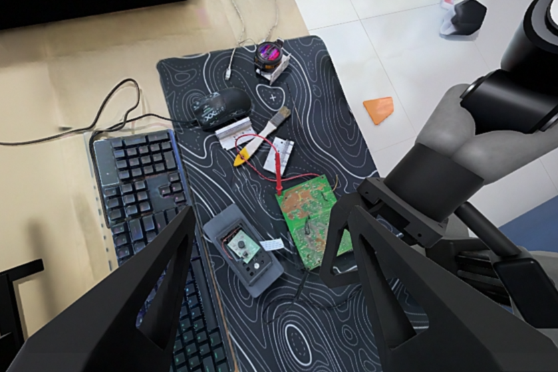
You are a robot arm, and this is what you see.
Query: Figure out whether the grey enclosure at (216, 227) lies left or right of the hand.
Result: Left, as far as I can tell.
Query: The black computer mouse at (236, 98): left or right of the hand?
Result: Left, judging by the image.
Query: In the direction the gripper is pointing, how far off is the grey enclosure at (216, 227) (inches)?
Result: About 5.8 inches.
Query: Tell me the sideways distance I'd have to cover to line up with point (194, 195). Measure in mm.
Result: Roughly 131 millimetres left for point (194, 195).
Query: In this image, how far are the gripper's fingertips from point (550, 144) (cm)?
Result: I'd put it at 21.1 centimetres.
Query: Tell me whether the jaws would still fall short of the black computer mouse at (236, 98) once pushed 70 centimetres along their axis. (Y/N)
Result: N
